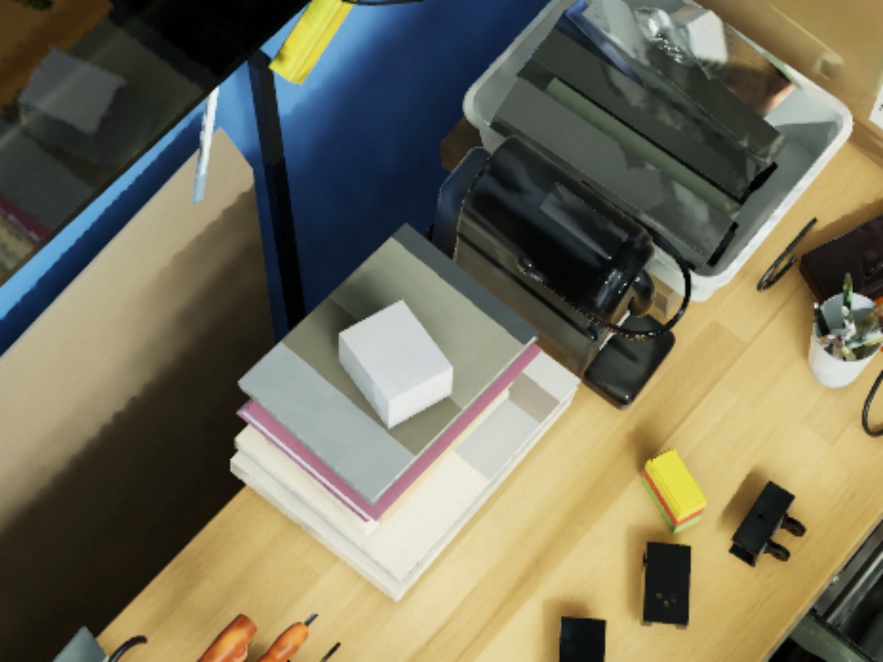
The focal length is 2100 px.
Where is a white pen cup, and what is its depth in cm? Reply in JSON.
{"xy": [819, 362], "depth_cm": 216.0}
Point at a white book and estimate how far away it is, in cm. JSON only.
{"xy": [419, 524], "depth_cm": 205.3}
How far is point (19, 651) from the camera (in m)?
2.69
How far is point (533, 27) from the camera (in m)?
2.23
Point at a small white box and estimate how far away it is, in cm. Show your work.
Pixel: (406, 389)
Edges: (363, 319), (427, 407)
Apparent size = sqrt((427 - 363)^2 + (407 - 319)^2) = 109 px
Physical size ≈ 10.4 cm
Depth = focal length * physical size / apparent size = 2100 * 10.4 / 109 = 200.4 cm
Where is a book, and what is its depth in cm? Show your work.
Pixel: (295, 368)
Edges: (303, 444), (471, 277)
Apparent size = sqrt((471 - 303)^2 + (444 - 277)^2) = 237 px
Physical size ≈ 23.8 cm
Depth = focal length * physical size / apparent size = 2100 * 23.8 / 237 = 210.9 cm
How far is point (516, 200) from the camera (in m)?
2.04
